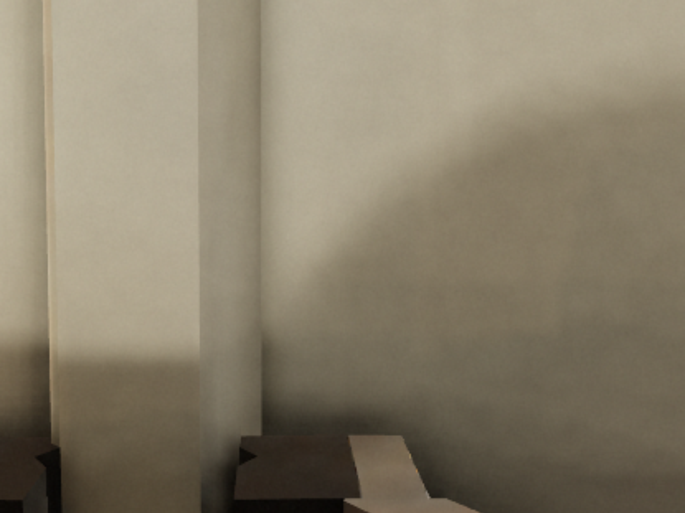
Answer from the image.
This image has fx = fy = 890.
**How much distance separates the camera from the spot at x=144, y=0 in cm?**
7.1 cm.

**Give the depth of the spot at x=137, y=505 relative to the camera. Give it in cm.**
7.7 cm.

**I'd like the distance from the camera to the spot at x=14, y=457. Give it in cm.**
7.3 cm.

**What's the distance between the spot at x=284, y=385 and the spot at x=14, y=457 in cm?**
2.5 cm.

**Any idea how far the spot at x=651, y=43 is from the spot at x=144, y=0 in cm?**
4.5 cm.

**In this image, is the spot at x=651, y=43 over 20 cm away from the camera?**
No.

